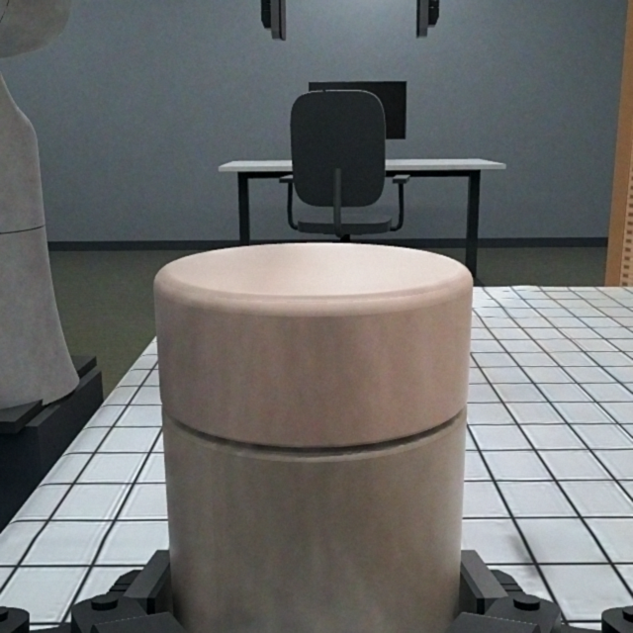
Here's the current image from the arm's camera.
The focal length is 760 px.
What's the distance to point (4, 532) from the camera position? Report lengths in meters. Point (4, 532) sits about 0.428 meters away.
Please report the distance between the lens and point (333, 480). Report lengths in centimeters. 13.2 centimeters.
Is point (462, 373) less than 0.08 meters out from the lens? Nope.
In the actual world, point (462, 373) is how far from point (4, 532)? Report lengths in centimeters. It comes to 36.6 centimeters.
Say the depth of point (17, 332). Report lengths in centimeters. I'd estimate 60.5 centimeters.
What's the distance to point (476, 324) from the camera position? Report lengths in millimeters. 867 millimeters from the camera.
